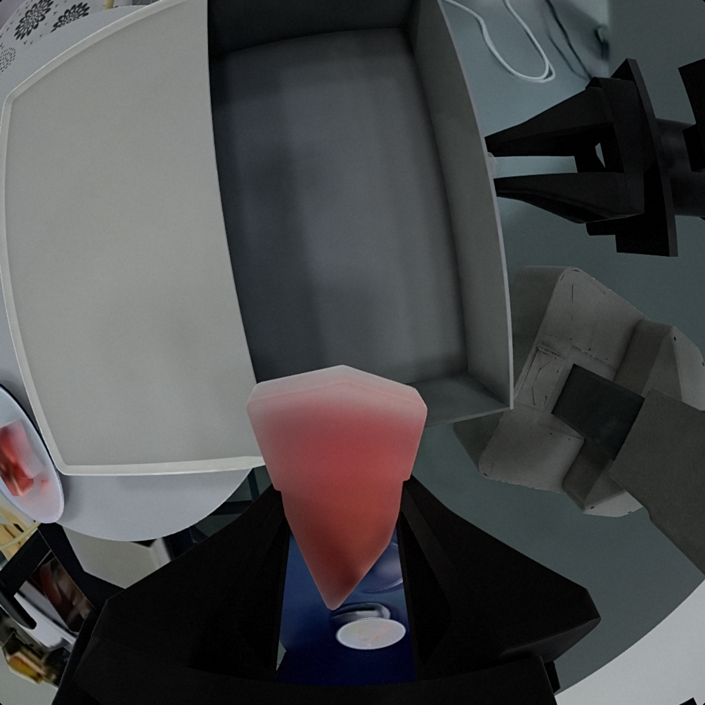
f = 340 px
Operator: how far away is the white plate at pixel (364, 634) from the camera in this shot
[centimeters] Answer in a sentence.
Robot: In this image, the depth of the white plate at pixel (364, 634) is roughly 60.8 cm.
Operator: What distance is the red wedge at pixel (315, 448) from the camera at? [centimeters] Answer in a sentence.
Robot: Along the camera's viewing axis, the red wedge at pixel (315, 448) is 8.9 cm out.
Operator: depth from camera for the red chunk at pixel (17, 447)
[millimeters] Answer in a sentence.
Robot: The range from the camera to the red chunk at pixel (17, 447) is 191 mm.
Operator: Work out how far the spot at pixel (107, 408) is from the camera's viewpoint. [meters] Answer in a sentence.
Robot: Measured from the camera, the spot at pixel (107, 408) is 0.141 m away.
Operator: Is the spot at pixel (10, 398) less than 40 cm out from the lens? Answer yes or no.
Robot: Yes.
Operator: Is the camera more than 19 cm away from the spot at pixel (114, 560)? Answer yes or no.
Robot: Yes.
